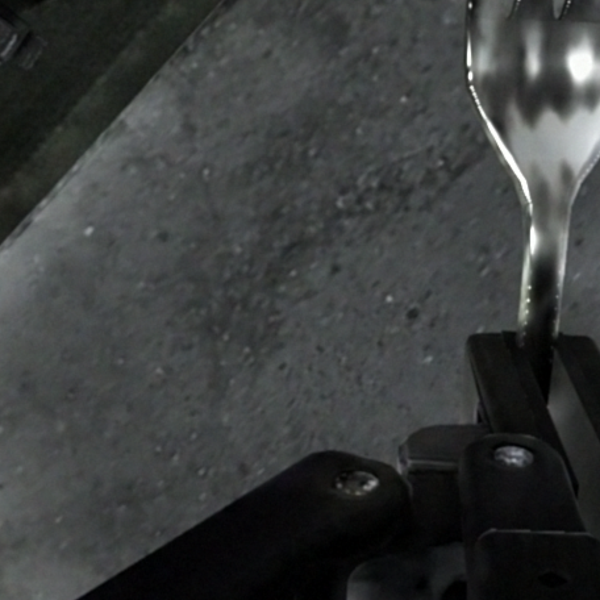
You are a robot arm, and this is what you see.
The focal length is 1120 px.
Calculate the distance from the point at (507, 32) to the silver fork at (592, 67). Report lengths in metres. That's roughly 0.013 m.
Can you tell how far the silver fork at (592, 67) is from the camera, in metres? 0.154 m, roughly.
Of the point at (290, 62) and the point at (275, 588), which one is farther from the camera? It's the point at (290, 62).
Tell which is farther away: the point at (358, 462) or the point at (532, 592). That's the point at (358, 462).
